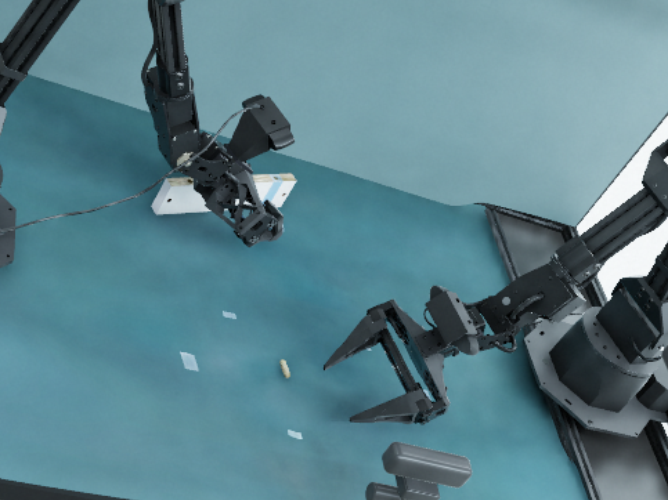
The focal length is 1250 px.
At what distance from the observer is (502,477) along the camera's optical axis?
161.0 cm

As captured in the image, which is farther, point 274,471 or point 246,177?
point 246,177

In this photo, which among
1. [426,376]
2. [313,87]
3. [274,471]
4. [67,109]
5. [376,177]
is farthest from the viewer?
[376,177]

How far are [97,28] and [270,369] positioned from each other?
1.812 ft

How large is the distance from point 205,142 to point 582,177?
2.583 ft

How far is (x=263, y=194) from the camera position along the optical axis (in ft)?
5.76

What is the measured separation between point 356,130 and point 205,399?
2.011 feet

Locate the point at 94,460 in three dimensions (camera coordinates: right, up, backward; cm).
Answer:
(-25.3, -22.3, -131.1)

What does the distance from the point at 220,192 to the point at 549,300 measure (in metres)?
0.42

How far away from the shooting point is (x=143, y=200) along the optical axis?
1.67 meters

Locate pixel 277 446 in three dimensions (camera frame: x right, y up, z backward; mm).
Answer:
(-66, -230, -1455)

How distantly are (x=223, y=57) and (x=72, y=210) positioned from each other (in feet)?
1.17

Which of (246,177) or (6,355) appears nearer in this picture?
(6,355)

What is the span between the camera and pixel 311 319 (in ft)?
5.43

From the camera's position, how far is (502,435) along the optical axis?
1672mm

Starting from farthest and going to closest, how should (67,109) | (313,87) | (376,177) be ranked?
(376,177)
(313,87)
(67,109)

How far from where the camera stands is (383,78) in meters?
1.86

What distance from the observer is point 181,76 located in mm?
1366

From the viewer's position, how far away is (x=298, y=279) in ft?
5.59

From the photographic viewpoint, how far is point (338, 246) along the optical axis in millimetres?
1804

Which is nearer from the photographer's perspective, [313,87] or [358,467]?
[358,467]

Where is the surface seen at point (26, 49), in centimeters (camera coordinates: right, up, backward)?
(-31.2, 20.4, -125.7)

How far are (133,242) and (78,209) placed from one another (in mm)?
83
